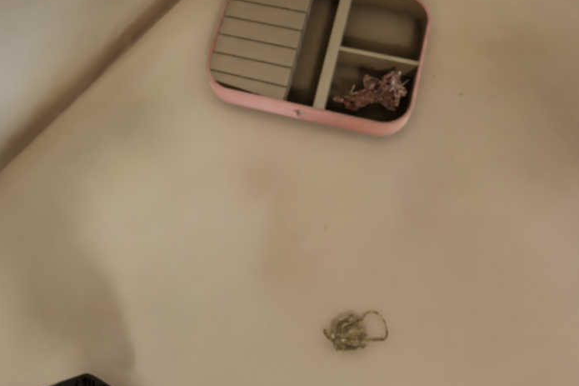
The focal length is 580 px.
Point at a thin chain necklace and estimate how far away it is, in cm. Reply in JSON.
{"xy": [350, 323], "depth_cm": 41.1}
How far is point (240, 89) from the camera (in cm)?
44.5
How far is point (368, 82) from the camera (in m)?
0.439
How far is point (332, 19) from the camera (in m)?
0.474
